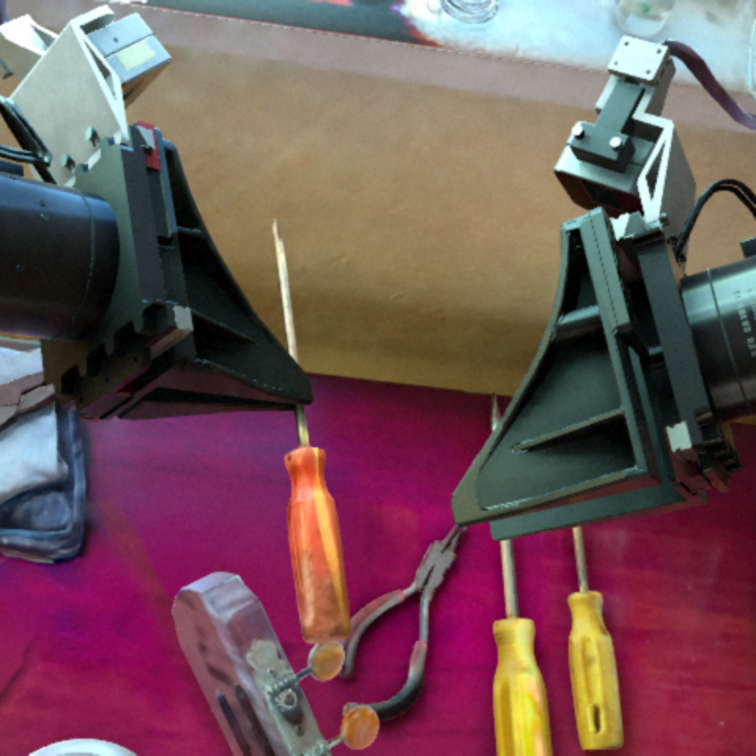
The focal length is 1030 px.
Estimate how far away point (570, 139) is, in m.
0.428
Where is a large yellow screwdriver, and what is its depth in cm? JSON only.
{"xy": [520, 700], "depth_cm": 60.1}
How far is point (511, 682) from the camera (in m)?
0.607
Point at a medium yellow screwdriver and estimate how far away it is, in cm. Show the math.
Position in the image: (583, 657)
Edges: (568, 641), (610, 636)
Size in the image = sqrt((610 - 568)^2 + (641 - 636)^2) = 42 px
Real size: about 2.5 cm
Distance from the camera = focal length * real size / size in the image = 1030 * 2.5 / 42 = 61.3 cm
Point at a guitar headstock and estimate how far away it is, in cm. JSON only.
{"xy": [248, 671], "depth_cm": 47.9}
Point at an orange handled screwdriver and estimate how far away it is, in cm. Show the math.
Position in the image: (315, 588)
Edges: (288, 526), (338, 519)
Size in the image = sqrt((338 - 288)^2 + (526 - 519)^2) = 50 px
Real size: about 2.0 cm
Distance from the camera = focal length * real size / size in the image = 1030 * 2.0 / 50 = 41.2 cm
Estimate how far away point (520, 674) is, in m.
0.608
